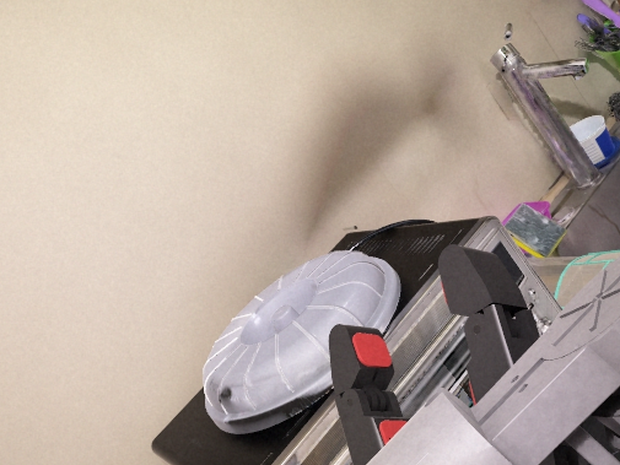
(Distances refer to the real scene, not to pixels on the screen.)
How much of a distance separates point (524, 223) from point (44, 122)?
32.62 inches

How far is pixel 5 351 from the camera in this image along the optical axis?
0.976 metres

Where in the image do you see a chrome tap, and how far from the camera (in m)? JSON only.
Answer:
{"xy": [576, 153], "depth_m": 1.411}

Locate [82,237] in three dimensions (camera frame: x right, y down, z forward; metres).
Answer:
(-0.327, 0.007, 1.039)

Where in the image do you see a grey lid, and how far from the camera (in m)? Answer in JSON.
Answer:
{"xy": [268, 376], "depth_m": 0.810}

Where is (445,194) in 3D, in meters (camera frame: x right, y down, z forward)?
(0.251, -0.071, 1.380)

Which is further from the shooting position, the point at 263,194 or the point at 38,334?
the point at 263,194

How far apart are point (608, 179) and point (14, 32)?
108.2cm

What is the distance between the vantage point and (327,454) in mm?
768

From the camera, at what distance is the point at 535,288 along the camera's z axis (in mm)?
931

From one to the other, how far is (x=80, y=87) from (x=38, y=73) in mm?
61

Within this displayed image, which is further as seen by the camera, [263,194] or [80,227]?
[263,194]

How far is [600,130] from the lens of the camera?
1446mm

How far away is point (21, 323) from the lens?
0.989m

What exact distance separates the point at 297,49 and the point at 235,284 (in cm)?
41.1

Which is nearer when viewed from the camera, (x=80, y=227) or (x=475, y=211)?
(x=80, y=227)

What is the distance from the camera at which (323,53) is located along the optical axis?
1.265 metres

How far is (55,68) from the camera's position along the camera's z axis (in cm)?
103.4

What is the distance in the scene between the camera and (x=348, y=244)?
3.714ft
